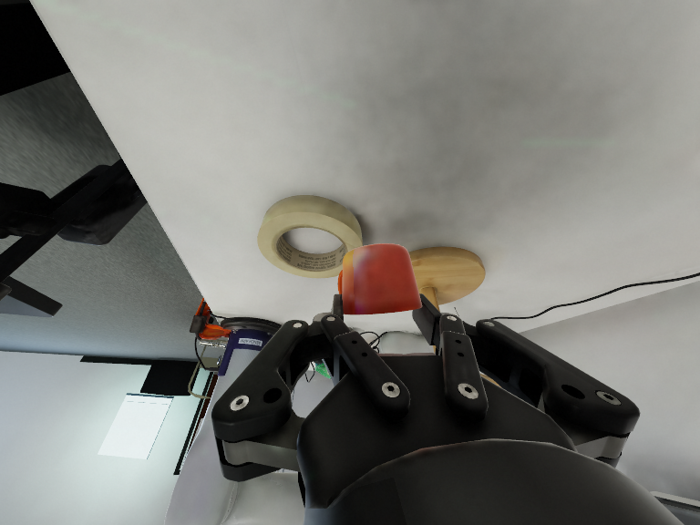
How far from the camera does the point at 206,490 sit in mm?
336

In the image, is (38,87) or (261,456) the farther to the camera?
(38,87)

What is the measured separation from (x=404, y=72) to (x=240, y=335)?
542 millimetres

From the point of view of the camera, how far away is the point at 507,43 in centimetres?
11.5

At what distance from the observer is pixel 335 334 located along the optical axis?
0.337 feet

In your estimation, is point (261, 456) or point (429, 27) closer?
point (261, 456)

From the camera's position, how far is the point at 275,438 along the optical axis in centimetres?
6.4

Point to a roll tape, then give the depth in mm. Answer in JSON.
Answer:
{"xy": [297, 212], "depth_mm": 182}

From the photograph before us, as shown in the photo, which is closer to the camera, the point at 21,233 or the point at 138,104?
the point at 138,104

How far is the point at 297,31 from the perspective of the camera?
0.112 meters

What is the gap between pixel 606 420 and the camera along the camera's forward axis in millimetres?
66

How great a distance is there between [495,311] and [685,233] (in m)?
0.253

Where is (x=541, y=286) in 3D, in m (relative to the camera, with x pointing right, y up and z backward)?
(0.322, -0.041, -0.345)

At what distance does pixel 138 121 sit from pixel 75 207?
22.3 cm

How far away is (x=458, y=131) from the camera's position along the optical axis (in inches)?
5.99

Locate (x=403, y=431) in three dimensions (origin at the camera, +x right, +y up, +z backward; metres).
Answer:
(0.016, -0.050, -0.061)

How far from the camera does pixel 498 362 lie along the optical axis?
11.8 centimetres

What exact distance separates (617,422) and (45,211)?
1.665ft

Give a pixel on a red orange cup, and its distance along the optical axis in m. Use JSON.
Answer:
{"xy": [375, 278], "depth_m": 0.129}
